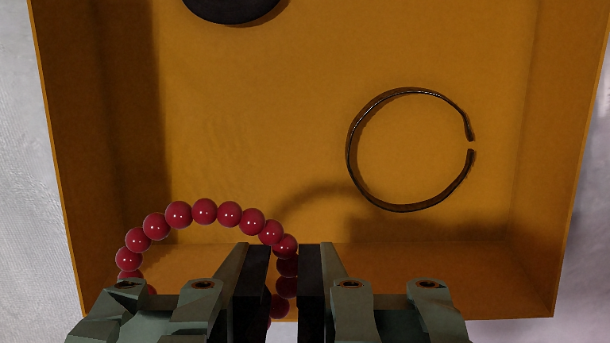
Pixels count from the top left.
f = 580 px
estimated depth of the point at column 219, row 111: 27.5 cm.
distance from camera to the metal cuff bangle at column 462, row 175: 28.4 cm.
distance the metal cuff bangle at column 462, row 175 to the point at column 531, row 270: 5.4 cm.
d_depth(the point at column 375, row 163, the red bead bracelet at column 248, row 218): 9.7 cm.
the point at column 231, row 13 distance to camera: 24.7 cm.
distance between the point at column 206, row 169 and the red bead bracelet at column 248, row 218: 10.3 cm.
